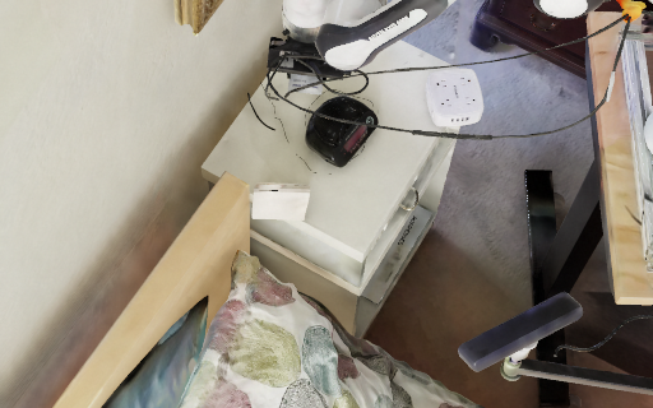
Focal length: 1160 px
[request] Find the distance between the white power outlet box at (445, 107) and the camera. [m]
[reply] 2.25 m
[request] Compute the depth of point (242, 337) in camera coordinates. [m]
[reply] 2.08 m
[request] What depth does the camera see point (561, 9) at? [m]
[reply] 1.68 m
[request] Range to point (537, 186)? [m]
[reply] 2.84 m
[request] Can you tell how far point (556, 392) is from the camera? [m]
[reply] 2.61 m
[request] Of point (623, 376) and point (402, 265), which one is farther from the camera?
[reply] Point (402, 265)
